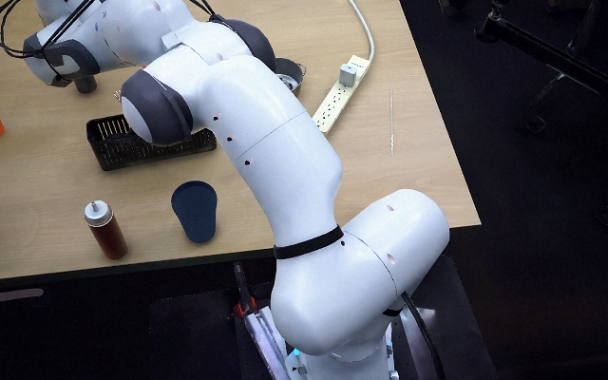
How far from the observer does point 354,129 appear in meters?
1.34

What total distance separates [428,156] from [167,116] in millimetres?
763

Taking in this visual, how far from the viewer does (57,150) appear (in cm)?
127.3

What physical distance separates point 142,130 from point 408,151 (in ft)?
2.44

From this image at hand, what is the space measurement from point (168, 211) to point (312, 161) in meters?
0.63

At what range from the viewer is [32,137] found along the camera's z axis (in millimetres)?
1291

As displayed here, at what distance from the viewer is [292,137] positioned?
64.3 centimetres

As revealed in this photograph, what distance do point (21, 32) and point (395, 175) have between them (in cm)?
102.7

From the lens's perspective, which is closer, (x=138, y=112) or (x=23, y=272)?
(x=138, y=112)

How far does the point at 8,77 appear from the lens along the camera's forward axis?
1.39 metres

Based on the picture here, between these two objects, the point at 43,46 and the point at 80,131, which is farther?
the point at 80,131

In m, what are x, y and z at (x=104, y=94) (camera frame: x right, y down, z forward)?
(-0.480, -0.229, 1.371)

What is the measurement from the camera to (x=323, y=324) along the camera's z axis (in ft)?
2.02

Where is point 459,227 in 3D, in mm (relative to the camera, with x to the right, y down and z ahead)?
(328, 79, 1206)

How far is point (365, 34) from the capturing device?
5.002 ft

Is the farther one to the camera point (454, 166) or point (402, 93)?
point (402, 93)

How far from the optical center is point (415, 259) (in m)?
0.67
